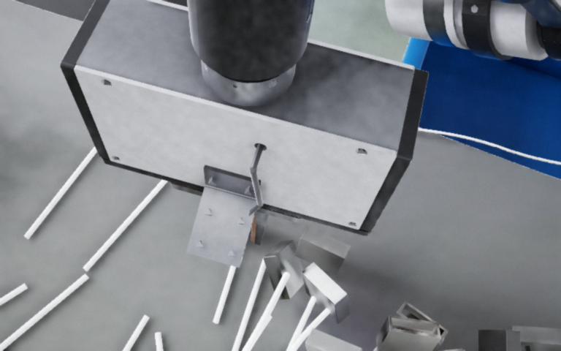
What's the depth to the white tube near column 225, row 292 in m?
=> 0.375 m
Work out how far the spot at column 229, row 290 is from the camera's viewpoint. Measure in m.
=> 0.379 m
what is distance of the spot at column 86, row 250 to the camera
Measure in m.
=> 0.385 m
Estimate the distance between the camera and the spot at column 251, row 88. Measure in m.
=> 0.216 m
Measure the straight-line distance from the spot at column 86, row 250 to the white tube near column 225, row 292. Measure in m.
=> 0.096 m
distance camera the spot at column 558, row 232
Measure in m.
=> 0.413 m
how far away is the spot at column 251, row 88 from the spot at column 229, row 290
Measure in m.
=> 0.196 m
